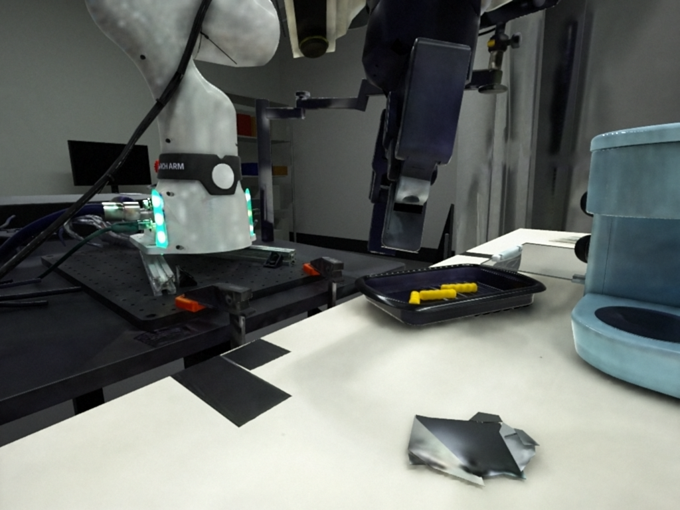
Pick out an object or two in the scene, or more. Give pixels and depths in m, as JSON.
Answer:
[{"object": "black baking tray", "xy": [489, 287], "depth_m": 0.573}]

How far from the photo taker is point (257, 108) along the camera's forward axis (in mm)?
835

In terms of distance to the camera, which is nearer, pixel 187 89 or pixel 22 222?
pixel 187 89

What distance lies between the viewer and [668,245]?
14.33 inches

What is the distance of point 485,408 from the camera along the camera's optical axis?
277 mm

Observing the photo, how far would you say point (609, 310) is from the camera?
1.175ft

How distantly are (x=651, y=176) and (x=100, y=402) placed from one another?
1.565 m

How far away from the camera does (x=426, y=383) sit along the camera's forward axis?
0.311 m

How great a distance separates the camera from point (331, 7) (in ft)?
0.829

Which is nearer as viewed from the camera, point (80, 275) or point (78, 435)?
point (78, 435)

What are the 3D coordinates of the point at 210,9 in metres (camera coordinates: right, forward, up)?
(-0.172, 0.486, 0.327)

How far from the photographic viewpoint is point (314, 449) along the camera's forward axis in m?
0.236

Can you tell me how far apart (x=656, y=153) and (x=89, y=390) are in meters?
0.486

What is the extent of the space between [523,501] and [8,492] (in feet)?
0.933

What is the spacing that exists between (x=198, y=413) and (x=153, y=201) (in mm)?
352

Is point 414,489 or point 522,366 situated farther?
point 522,366

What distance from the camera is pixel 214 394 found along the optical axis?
0.968ft

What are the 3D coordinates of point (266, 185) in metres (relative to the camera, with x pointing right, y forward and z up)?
(-0.175, 0.868, 0.165)
